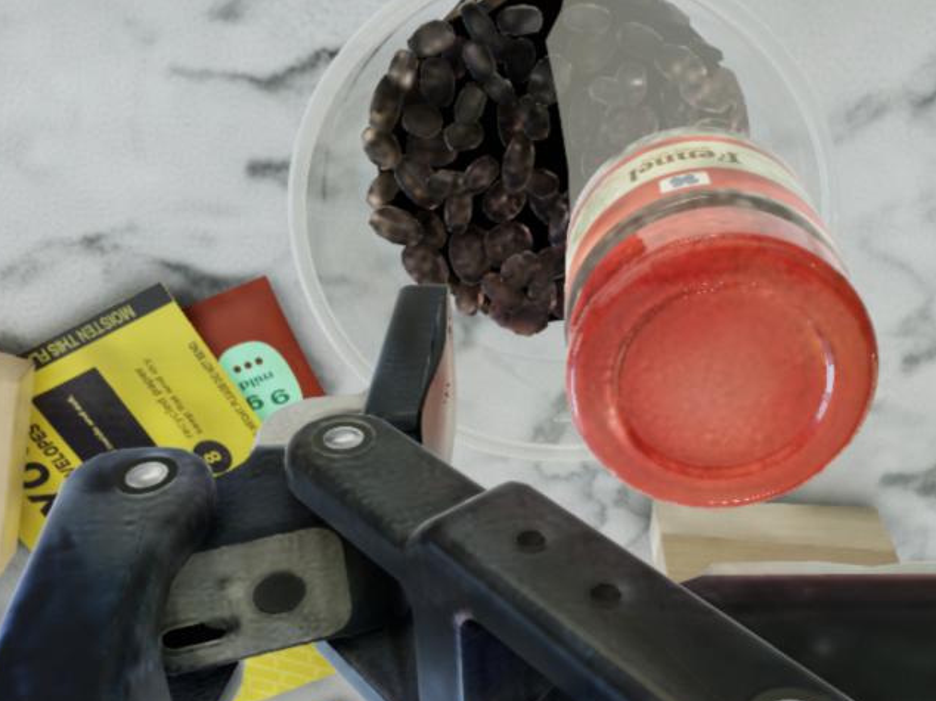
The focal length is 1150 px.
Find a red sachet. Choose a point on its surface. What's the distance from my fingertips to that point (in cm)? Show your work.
Where the fingertips would meet: pixel (740, 303), depth ≈ 17.3 cm
Red sachet: pixel (239, 335), depth ≈ 34.4 cm
Forward = object depth − fingertip depth = 34.4 − 17.3 = 17.1 cm
Right of the fingertips ≈ -12.1 cm
Down from the fingertips ≈ 0.1 cm
Straight-line distance = √(forward² + right² + down²) = √(17.1² + (-12.1)² + 0.1²) = 20.9 cm
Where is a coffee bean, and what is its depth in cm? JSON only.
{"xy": [467, 251], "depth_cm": 24.2}
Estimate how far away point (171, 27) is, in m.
0.308
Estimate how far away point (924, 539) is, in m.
0.392
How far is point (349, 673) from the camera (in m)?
0.120
